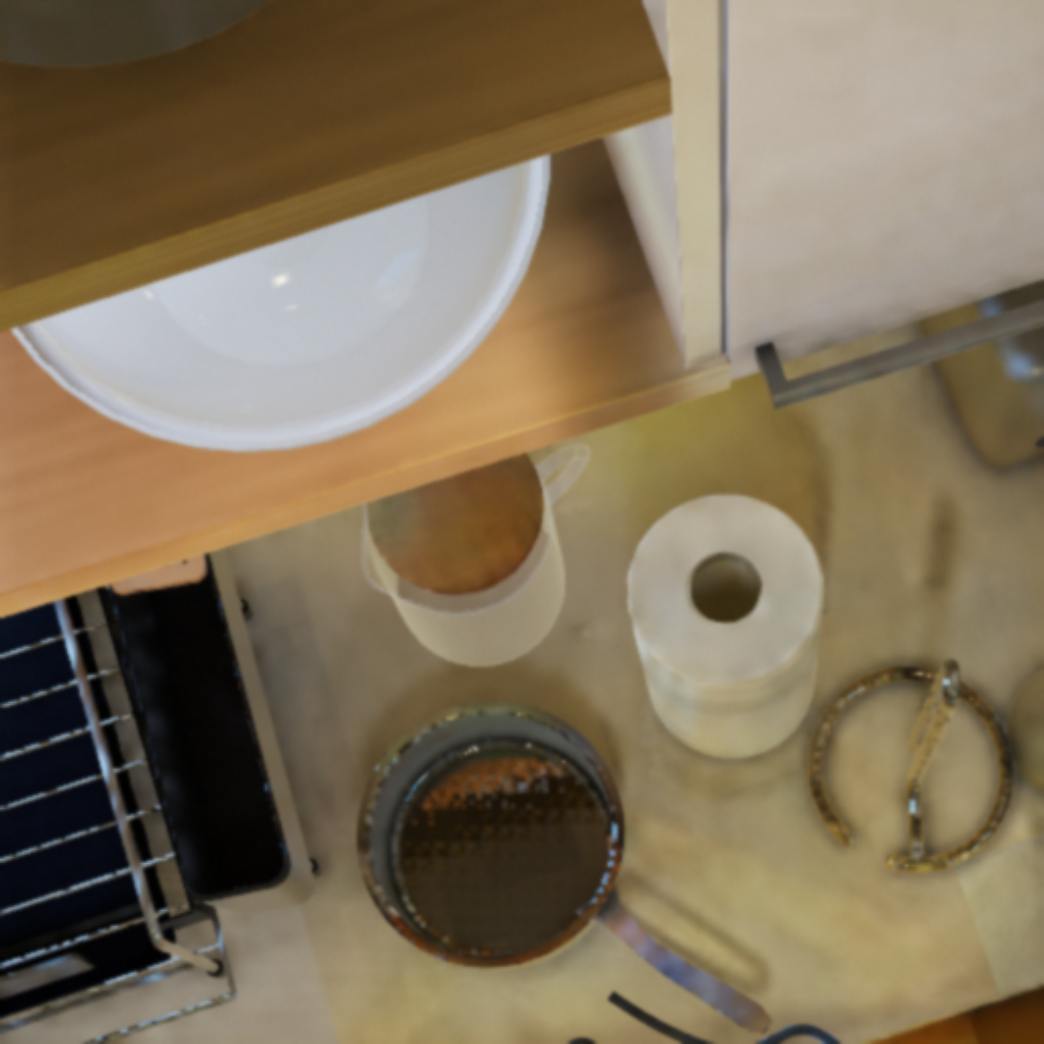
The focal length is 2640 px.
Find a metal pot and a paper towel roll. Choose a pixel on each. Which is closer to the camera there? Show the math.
Metal pot: pixel (445, 863), depth: about 179.2 cm
Paper towel roll: pixel (751, 631), depth: about 154.4 cm
Depths: 154.4 < 179.2
Closer to the camera: paper towel roll
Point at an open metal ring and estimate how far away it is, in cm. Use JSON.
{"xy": [943, 692], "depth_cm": 155.5}
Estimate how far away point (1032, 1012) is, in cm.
209.4
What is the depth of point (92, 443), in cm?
132.8
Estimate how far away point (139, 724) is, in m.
1.72
